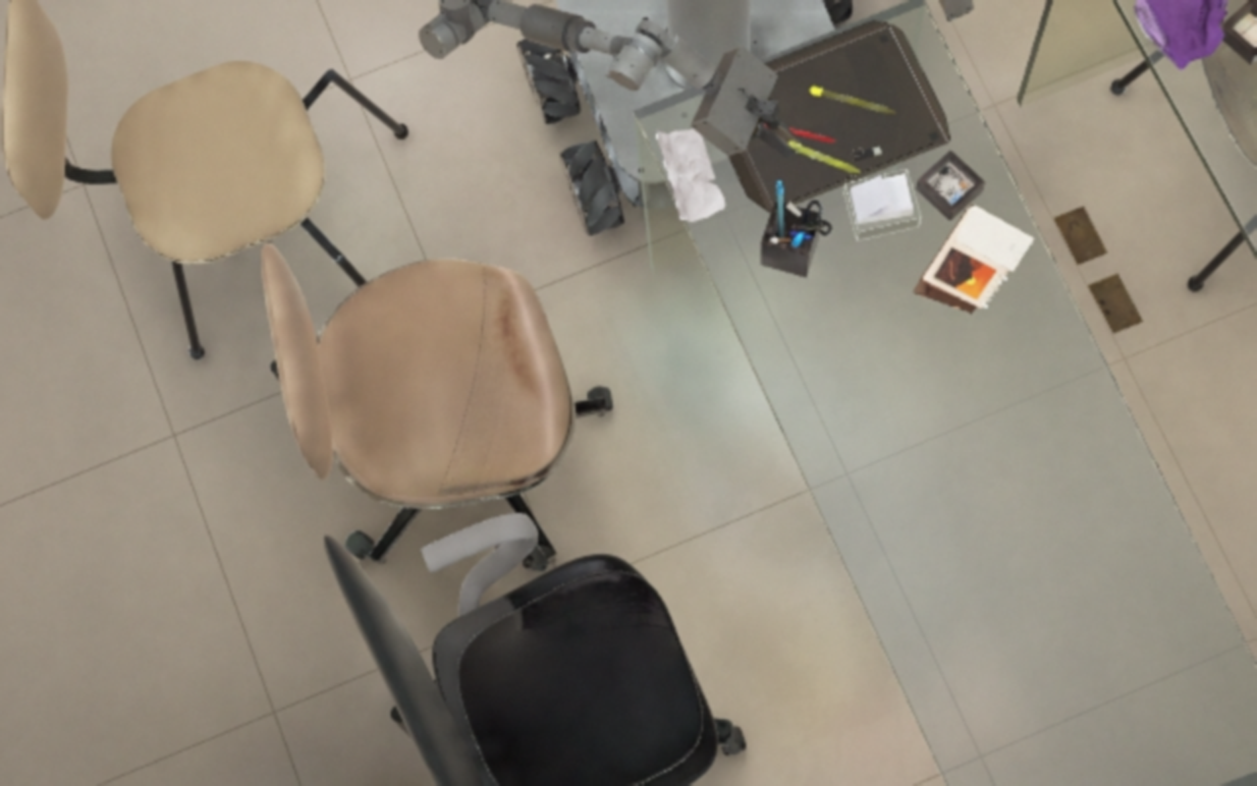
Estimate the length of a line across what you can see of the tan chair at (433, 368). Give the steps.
Real span ≈ 45.9 cm
Edges: (423, 508), (442, 257)
Span in pixels = √((442 - 423)² + (508 - 257)²) = 252 px
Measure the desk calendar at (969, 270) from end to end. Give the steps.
Real span ≈ 16.5 cm
Edges: (947, 304), (1003, 220)
Span in pixels = √((1003 - 947)² + (304 - 220)²) = 101 px
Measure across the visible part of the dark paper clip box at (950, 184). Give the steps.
Real span ≈ 8.5 cm
Edges: (931, 204), (968, 167)
Span in pixels = √((968 - 931)² + (204 - 167)²) = 52 px
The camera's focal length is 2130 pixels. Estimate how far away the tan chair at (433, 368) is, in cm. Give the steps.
Depth = focal length × real span / span in pixels = 2130 × 45.9 / 252 = 388.0 cm
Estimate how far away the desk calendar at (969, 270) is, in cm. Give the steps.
Depth = focal length × real span / span in pixels = 2130 × 16.5 / 101 = 348.0 cm
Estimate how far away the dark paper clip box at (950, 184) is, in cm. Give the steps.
Depth = focal length × real span / span in pixels = 2130 × 8.5 / 52 = 348.2 cm
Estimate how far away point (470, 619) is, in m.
3.628
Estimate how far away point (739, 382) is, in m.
4.231
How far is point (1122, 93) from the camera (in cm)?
436.7
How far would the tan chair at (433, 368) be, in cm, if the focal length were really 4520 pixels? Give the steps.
Depth = focal length × real span / span in pixels = 4520 × 45.9 / 252 = 823.3 cm
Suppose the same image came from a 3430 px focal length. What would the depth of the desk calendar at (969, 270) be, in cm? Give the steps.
Depth = focal length × real span / span in pixels = 3430 × 16.5 / 101 = 560.3 cm
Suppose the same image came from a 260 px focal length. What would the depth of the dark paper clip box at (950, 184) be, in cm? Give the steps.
Depth = focal length × real span / span in pixels = 260 × 8.5 / 52 = 42.5 cm
